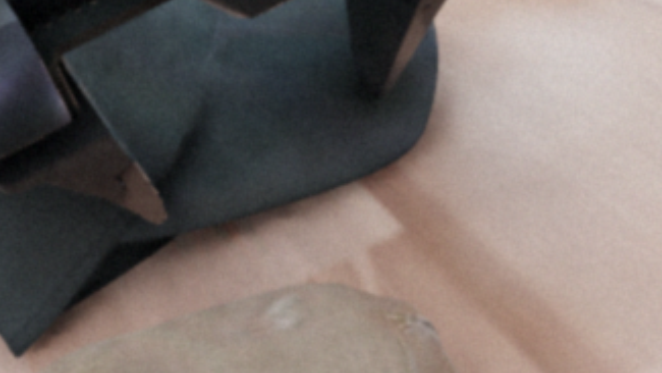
Now determine: the surface at 628,310 or the surface at 367,13, which is farther from the camera?
Answer: the surface at 367,13
distance camera the surface at 406,147
[millimetres]
Answer: 270 millimetres
The surface at 595,186 is less than 180 millimetres from camera, true? (yes/no)
Answer: no
Say the depth of the surface at 652,11. [millimetres]
Answer: 304 millimetres
Camera-to-surface at 288,186 range (millimetres)?
Answer: 259 millimetres
